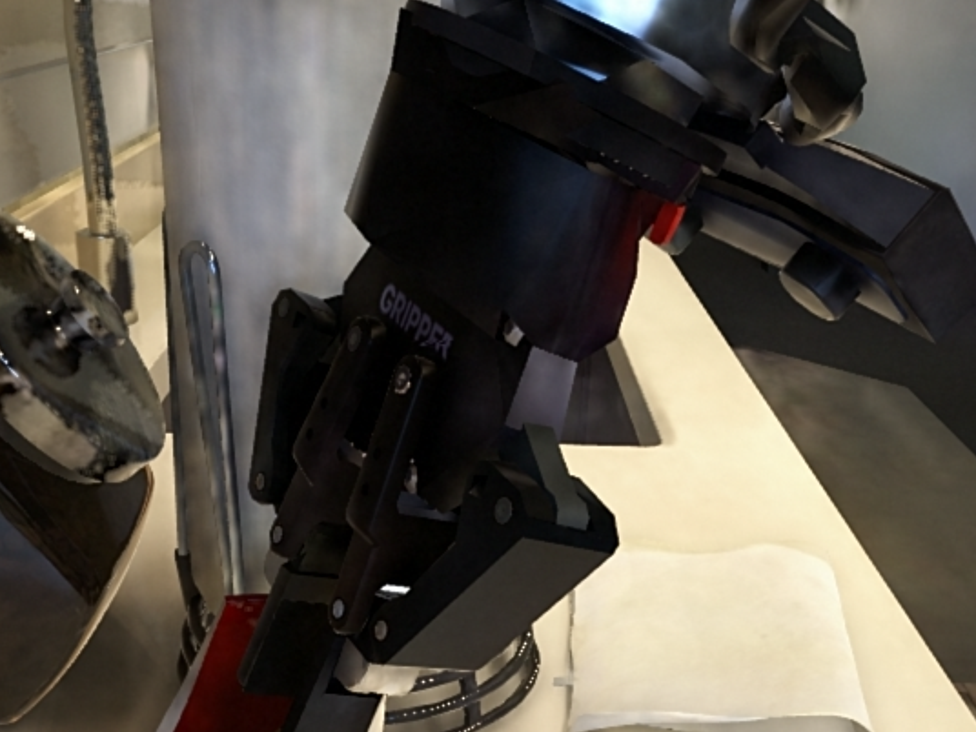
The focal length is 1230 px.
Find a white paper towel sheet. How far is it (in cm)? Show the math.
Location: (736, 627)
Edge pixels: (573, 624), (853, 660)
Size in pixels = √((853 - 573)² + (660 - 624)²) = 282 px
Physical size ≈ 13.6 cm
Distance from the camera = focal length · physical size / size in pixels = 1230 · 13.6 / 282 = 59.3 cm
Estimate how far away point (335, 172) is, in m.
0.42
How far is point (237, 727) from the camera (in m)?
0.42
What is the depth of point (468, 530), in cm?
25.8
